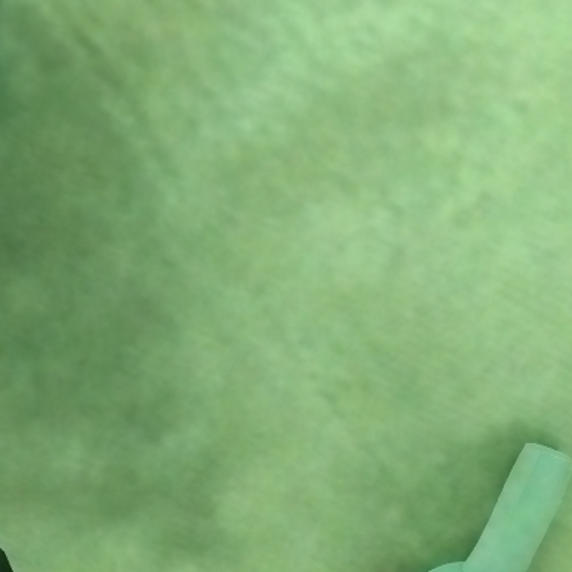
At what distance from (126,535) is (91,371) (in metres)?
0.045

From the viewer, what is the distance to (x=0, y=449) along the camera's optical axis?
0.564ft

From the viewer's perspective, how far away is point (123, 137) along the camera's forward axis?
0.139 meters

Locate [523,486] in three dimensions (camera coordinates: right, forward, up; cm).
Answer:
(4.9, 13.2, -4.2)

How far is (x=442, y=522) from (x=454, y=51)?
0.104 m

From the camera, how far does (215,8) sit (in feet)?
0.429

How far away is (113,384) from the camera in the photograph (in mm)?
161

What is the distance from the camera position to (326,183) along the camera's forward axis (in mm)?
135

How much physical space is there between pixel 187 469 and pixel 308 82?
0.301 feet

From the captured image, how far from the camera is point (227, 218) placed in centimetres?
14.1

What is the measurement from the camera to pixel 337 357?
0.478 ft

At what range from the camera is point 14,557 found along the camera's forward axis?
182 mm

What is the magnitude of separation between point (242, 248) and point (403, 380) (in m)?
0.044

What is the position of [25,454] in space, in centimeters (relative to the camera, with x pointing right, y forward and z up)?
(-6.1, 17.1, -4.1)

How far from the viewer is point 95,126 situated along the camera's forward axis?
140mm

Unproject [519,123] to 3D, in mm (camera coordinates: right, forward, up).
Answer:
(44, 123, 30)

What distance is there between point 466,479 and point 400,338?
0.038m
